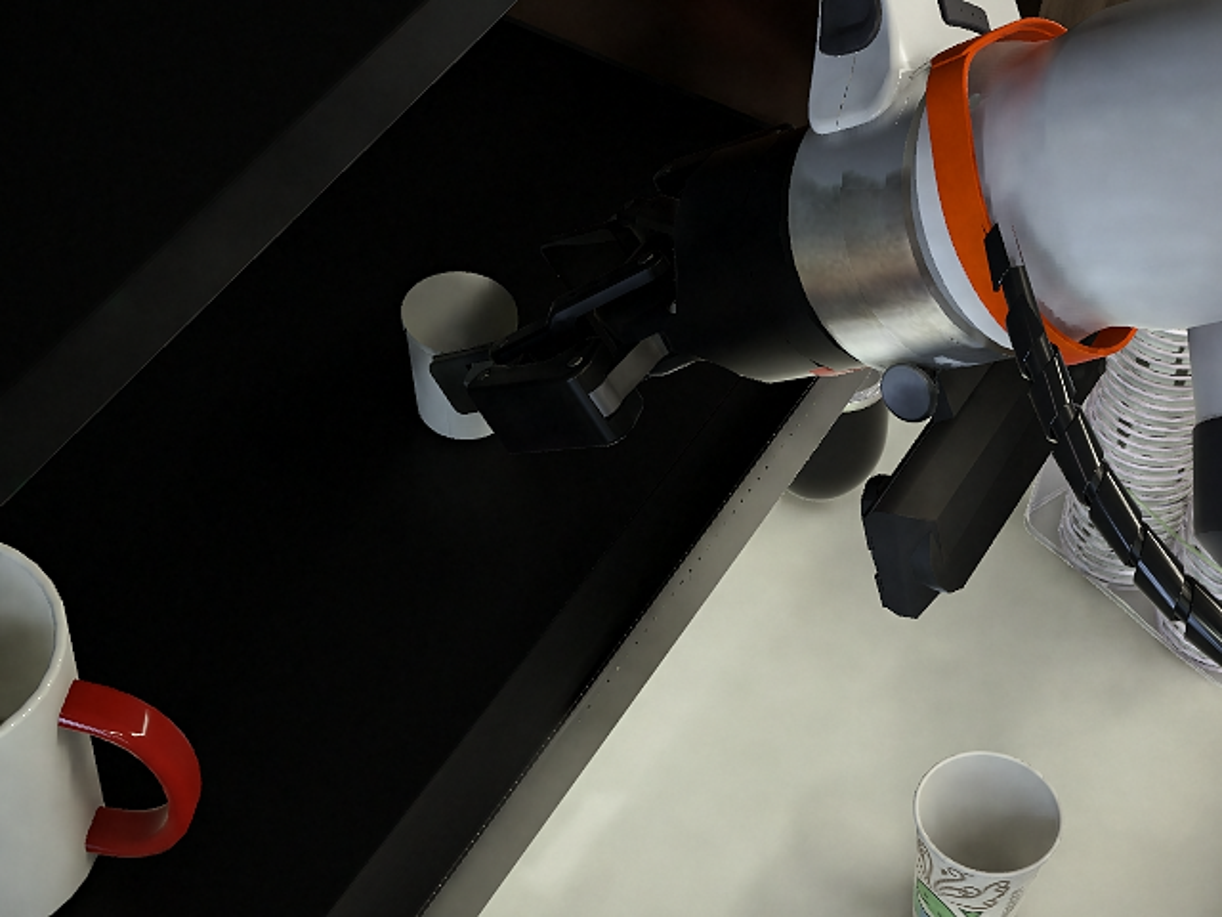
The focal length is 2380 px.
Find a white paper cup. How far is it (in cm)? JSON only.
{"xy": [1012, 826], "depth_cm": 144.6}
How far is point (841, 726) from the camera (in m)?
1.566
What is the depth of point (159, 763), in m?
0.663
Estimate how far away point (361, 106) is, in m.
0.517
